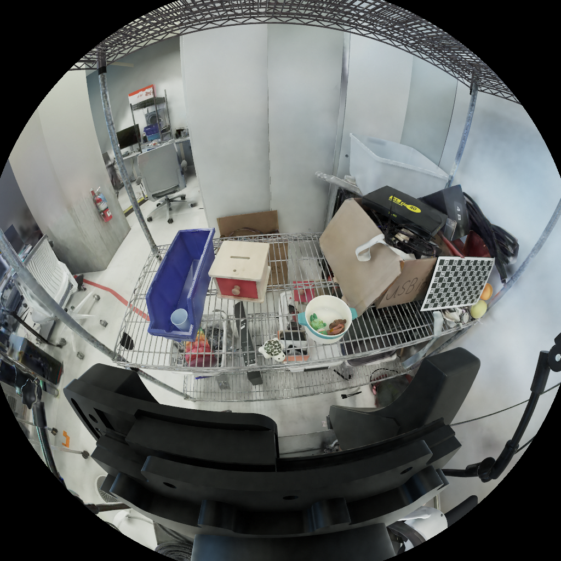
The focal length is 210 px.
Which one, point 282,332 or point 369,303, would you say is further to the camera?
point 282,332

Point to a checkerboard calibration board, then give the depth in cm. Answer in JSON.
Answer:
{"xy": [445, 284], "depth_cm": 49.6}

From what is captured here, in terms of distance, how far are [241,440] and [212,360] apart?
3.075 ft

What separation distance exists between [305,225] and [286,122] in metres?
0.790

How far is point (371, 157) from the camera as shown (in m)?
0.726

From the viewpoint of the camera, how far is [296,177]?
124.2cm

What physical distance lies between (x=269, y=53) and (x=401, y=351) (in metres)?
1.747

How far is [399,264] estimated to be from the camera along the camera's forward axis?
449 mm

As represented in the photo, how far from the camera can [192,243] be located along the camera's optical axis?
0.670 meters

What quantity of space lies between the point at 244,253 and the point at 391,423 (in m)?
0.572

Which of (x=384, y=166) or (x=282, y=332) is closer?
(x=384, y=166)

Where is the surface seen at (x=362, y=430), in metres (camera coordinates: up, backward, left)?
(-0.074, -0.077, -0.041)

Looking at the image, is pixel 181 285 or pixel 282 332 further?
pixel 282 332

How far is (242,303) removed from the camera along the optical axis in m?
1.162

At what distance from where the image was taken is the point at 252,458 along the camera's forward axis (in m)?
0.025

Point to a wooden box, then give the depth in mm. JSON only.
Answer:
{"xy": [234, 271], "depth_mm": 554}

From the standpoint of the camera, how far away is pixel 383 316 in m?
0.709

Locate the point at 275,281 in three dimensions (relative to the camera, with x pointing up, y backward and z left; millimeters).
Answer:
(-10, -1467, 37)

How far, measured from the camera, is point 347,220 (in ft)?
2.154

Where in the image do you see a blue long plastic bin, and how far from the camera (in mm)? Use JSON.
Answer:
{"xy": [184, 276], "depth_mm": 651}
